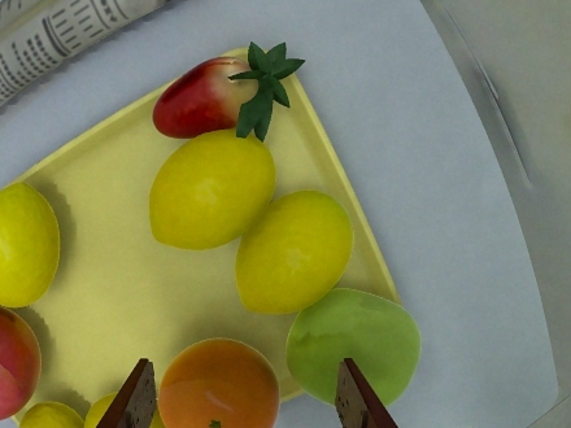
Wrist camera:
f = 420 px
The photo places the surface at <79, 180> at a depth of 0.251 meters.
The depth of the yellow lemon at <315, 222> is 0.214 meters.
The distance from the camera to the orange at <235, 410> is 0.213 meters.
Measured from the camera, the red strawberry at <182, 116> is 0.217 meters away.
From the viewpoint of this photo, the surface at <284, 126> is 0.257 meters away.
